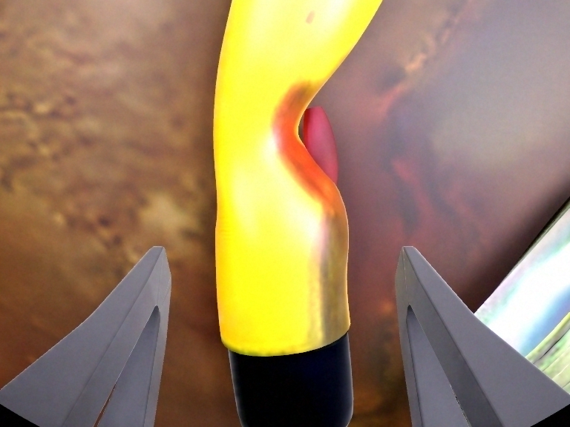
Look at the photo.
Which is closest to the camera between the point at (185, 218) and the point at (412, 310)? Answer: point at (412, 310)
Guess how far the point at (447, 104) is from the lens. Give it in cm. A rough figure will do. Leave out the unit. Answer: 21
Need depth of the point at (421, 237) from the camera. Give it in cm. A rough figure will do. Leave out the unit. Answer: 21
